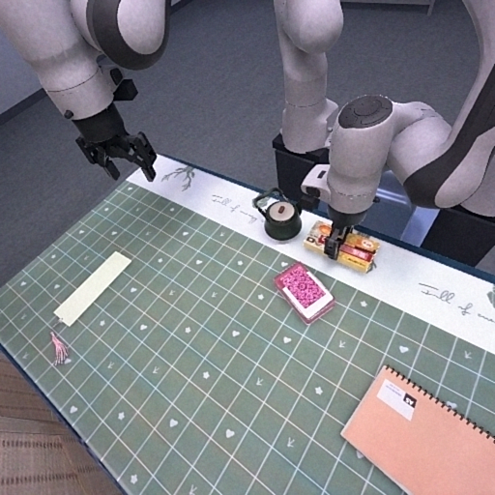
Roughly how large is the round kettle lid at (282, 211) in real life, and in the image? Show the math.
Actual span ~ 5.7 cm
Endpoints: (269, 211), (293, 211)
Span in the image = 293 - 269 = 24 px
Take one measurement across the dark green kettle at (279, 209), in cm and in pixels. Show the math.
Actual span ~ 13.8 cm
Endpoints: (271, 188), (292, 238)
Span in the image = sqrt((292 - 271)**2 + (238 - 188)**2) = 54 px
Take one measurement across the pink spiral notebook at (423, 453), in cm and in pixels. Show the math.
Actual span ~ 15.1 cm
Endpoints: (400, 488), (452, 410)
Span in the image = sqrt((452 - 400)**2 + (488 - 410)**2) = 94 px
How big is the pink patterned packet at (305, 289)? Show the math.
Actual span ~ 8.7 cm
Endpoints: (290, 271), (315, 301)
Span in the image = sqrt((315 - 290)**2 + (301 - 271)**2) = 39 px
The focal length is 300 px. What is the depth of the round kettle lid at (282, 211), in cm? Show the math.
Depth = focal length * actual span / span in the image = 300 * 5.7 / 24 = 71.2 cm
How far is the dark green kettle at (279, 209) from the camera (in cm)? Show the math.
Depth = focal length * actual span / span in the image = 300 * 13.8 / 54 = 76.7 cm
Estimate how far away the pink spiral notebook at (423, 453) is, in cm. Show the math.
Depth = focal length * actual span / span in the image = 300 * 15.1 / 94 = 48.2 cm
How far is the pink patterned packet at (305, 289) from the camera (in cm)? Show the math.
Depth = focal length * actual span / span in the image = 300 * 8.7 / 39 = 66.9 cm
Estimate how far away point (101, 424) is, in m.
0.580
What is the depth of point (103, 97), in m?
0.471
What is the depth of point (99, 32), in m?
0.367
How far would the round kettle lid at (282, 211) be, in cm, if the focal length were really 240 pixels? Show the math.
Depth = focal length * actual span / span in the image = 240 * 5.7 / 24 = 57.0 cm
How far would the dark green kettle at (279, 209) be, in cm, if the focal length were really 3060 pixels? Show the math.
Depth = focal length * actual span / span in the image = 3060 * 13.8 / 54 = 782.0 cm
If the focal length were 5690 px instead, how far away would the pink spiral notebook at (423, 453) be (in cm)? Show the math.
Depth = focal length * actual span / span in the image = 5690 * 15.1 / 94 = 914.0 cm
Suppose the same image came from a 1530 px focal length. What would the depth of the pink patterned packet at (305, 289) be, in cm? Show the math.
Depth = focal length * actual span / span in the image = 1530 * 8.7 / 39 = 341.3 cm
